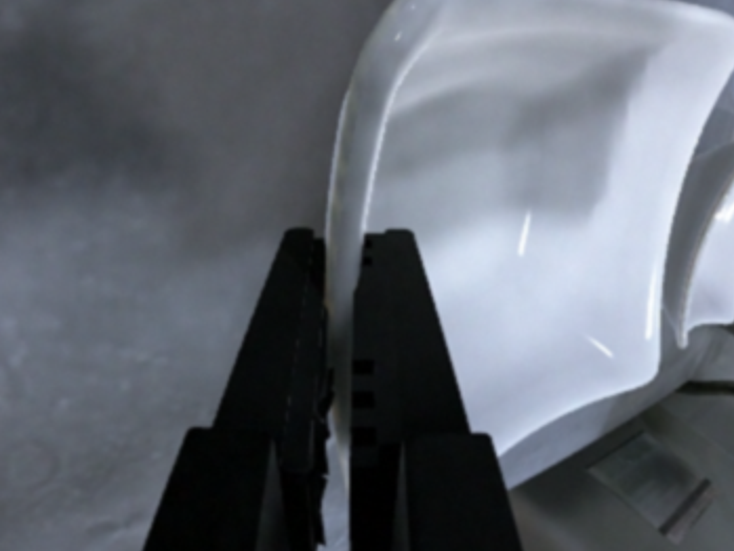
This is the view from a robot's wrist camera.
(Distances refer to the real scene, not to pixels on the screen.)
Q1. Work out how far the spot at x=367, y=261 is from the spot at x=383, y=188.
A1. 2.9cm

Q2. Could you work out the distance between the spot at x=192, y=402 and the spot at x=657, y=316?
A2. 10.3cm

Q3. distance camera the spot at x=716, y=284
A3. 22.1cm

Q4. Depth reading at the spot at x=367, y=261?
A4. 6.4cm

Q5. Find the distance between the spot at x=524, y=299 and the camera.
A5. 11.5cm

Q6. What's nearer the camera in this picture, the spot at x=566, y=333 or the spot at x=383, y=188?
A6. the spot at x=383, y=188

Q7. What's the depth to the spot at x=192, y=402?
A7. 11.1cm

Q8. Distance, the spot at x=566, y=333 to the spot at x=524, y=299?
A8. 1.2cm

